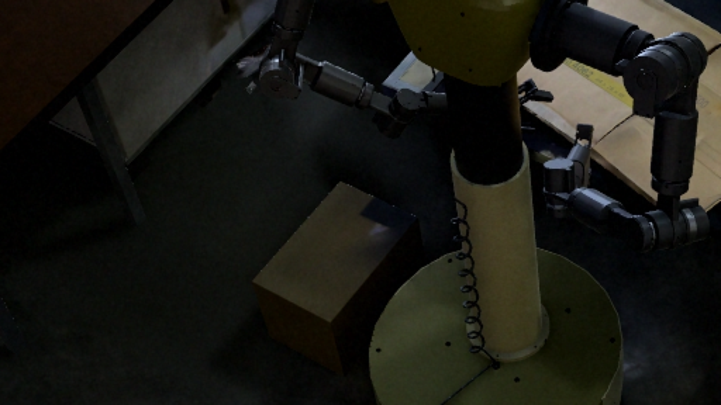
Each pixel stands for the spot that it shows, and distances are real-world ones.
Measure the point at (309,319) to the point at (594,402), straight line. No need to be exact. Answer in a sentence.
The direct distance between the point at (309,319) and the point at (594,402) works out to 0.8 metres.

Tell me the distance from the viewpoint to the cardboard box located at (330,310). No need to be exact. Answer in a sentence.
The cardboard box located at (330,310) is at a depth of 3.8 metres.

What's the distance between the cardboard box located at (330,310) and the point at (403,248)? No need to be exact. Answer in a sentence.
The point at (403,248) lies at a distance from the cardboard box located at (330,310) of about 0.3 metres.

